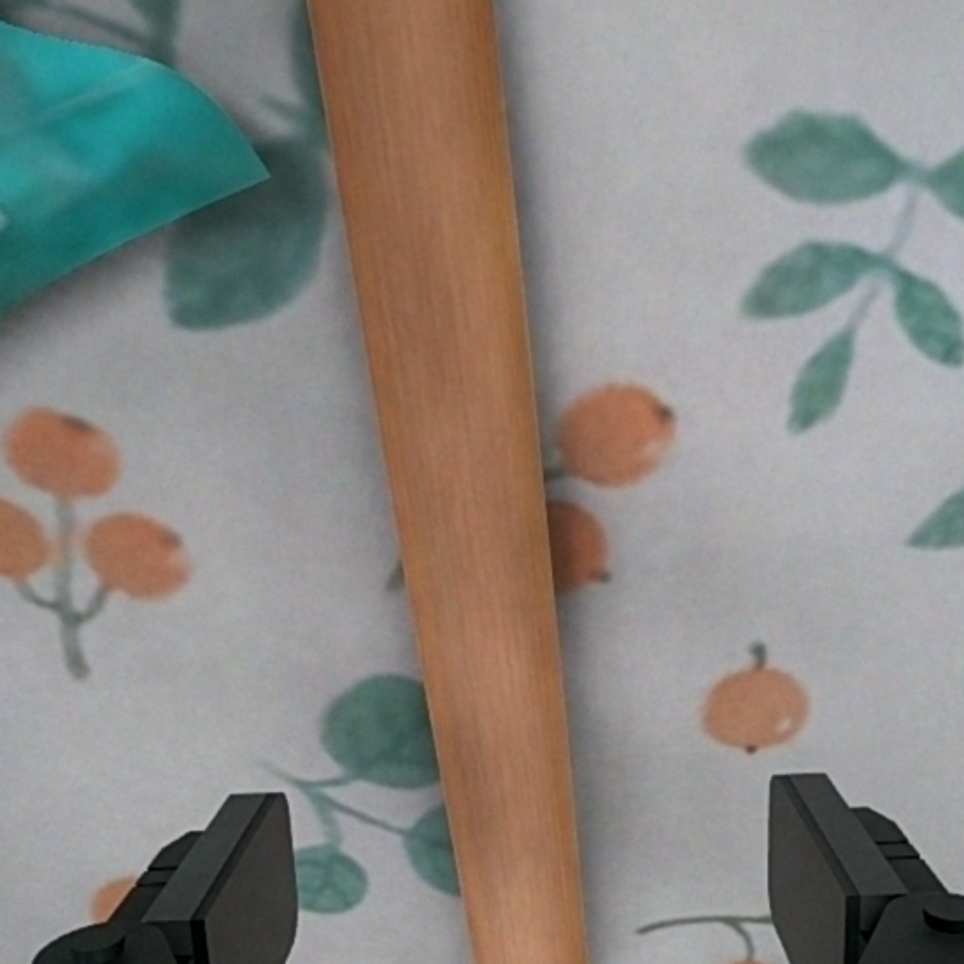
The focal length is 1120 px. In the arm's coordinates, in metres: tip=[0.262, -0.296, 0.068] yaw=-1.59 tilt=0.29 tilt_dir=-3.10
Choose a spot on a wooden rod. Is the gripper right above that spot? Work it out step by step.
Wooden rod: pixel (489, 645)
Where the gripper would land: (523, 629)
Error right in the picture ~ -0.006 m
Error up in the picture ~ -0.001 m
Picture right, in the arm's axes = (cos(yaw), sin(yaw)) = (cos(-1.59), sin(-1.59)) = (-0.019, -1.000)
Picture up, in the arm's axes = (-sin(yaw), cos(yaw)) = (1.000, -0.019)
Move = error right * picture right + error up * picture up = -0.006 * (-0.019, -1.000) + (-0.001) * (1.000, -0.019) = (-0.001, 0.006) m
New position = tip + move = (0.262, -0.296) + (-0.001, 0.006) = (0.261, -0.290) m
Length of the move = sqrt((-0.001)**2 + 0.006**2) = 0.006 m
Lined up (within 0.02 m)? 0.006 < 0.02, so yes
